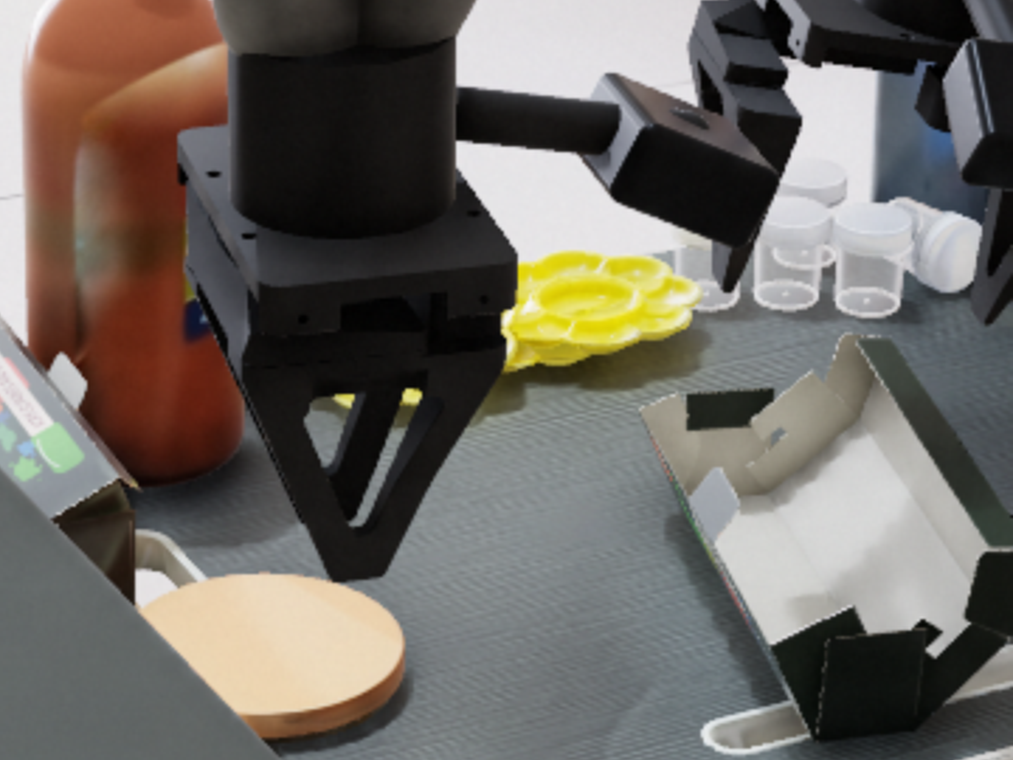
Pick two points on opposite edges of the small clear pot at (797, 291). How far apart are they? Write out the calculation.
Actual size: about 2.5 cm
Edges: (754, 275), (821, 278)
Size in pixels = sqrt((821 - 754)^2 + (278 - 275)^2) = 67 px
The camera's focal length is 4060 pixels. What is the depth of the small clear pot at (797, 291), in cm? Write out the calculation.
Distance from the camera = focal length * actual size / size in pixels = 4060 * 2.5 / 67 = 151.5 cm
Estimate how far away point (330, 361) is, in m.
0.995
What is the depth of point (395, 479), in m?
1.033
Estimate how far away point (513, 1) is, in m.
2.528
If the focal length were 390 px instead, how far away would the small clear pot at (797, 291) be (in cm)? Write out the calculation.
Distance from the camera = focal length * actual size / size in pixels = 390 * 2.5 / 67 = 14.6 cm
